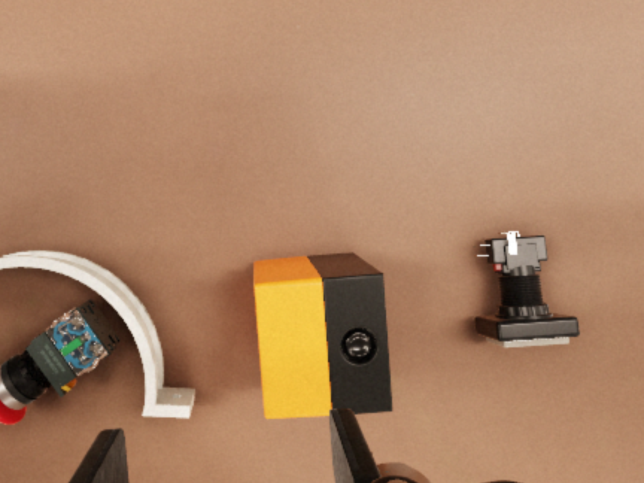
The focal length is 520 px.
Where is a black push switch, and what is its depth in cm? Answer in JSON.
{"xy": [528, 307], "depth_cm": 30.4}
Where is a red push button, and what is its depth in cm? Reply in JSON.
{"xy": [15, 391], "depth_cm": 30.3}
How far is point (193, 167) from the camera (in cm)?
33.0
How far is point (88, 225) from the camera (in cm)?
33.2
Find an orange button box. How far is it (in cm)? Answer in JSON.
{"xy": [309, 322], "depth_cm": 25.5}
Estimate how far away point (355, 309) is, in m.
0.254
